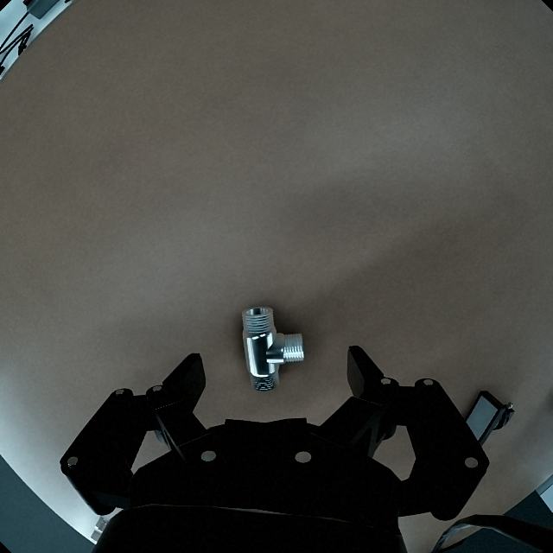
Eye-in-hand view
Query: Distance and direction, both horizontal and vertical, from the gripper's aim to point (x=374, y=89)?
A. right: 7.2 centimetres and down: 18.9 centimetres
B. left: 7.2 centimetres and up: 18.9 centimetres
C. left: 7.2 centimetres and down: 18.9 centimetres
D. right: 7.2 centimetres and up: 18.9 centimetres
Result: D.
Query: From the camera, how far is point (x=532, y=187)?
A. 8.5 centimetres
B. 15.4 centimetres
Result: B.
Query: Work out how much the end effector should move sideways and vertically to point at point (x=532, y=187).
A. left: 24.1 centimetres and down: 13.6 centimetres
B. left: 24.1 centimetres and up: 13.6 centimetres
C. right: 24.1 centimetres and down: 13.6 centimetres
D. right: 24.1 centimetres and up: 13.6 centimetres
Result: D.
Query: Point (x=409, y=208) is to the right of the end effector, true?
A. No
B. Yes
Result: B.
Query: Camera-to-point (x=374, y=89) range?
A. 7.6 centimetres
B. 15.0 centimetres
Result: B.
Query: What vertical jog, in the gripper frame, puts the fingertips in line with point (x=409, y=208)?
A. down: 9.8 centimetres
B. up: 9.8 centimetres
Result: B.
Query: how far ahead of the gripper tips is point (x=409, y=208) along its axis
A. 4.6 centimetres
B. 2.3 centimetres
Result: B.
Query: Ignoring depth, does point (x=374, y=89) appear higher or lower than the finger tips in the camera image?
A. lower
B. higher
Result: B.
